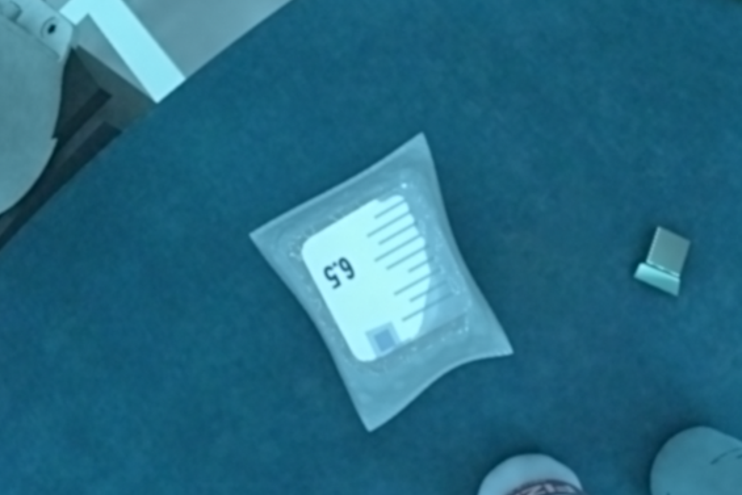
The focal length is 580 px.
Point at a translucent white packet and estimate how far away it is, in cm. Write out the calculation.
Pixel: (411, 326)
Endpoints: (337, 186), (446, 371)
Apparent size = sqrt((446 - 337)^2 + (371 - 186)^2) = 215 px
True size: about 11.6 cm
Distance = focal length * true size / apparent size = 580 * 11.6 / 215 = 31.3 cm
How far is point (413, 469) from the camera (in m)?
0.325
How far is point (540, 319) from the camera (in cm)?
32.4
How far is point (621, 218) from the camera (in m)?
0.324
